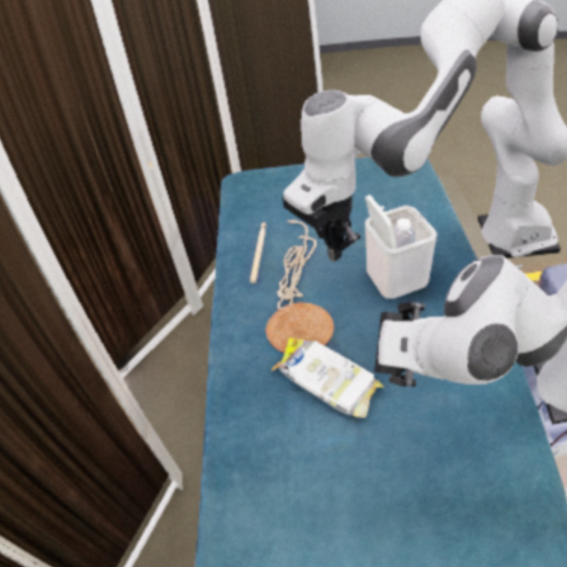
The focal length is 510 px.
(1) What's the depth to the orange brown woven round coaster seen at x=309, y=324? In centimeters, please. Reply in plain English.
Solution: The depth is 121cm.
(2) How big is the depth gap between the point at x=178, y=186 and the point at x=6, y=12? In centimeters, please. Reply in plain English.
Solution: That's about 85cm.
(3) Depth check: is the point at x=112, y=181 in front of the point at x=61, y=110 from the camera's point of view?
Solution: No.
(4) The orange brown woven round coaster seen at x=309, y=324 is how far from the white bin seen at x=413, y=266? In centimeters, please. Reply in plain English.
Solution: ~28cm
